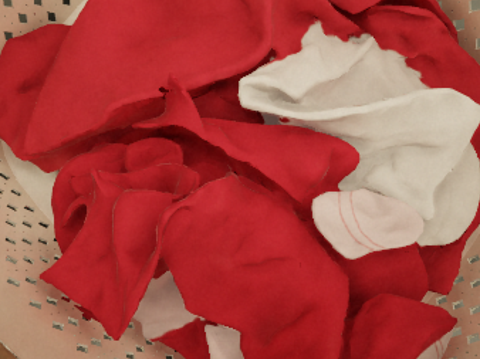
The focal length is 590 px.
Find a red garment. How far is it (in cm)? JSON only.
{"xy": [168, 222], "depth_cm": 21.1}
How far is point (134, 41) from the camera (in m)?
0.278
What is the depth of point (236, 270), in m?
0.238
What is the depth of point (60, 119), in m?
0.281
